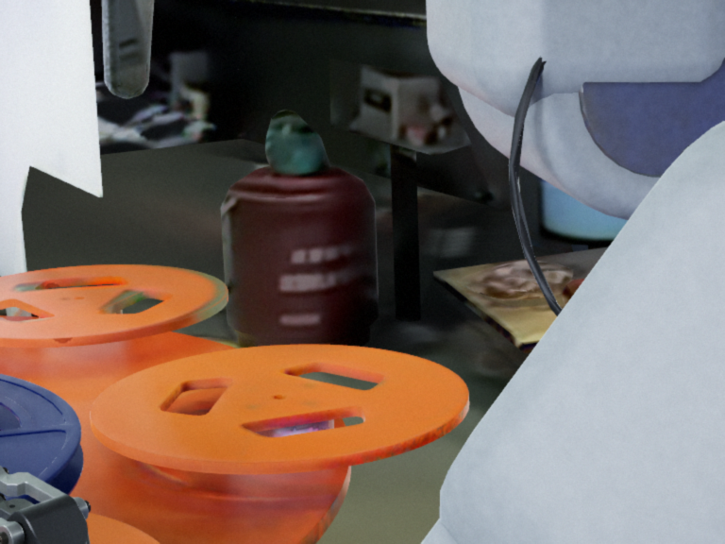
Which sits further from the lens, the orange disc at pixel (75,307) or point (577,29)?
The orange disc at pixel (75,307) is farther.
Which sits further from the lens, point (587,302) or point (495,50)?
Point (495,50) is farther.
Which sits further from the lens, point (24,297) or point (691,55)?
Point (24,297) is farther.
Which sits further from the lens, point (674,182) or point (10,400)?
Point (10,400) is farther.
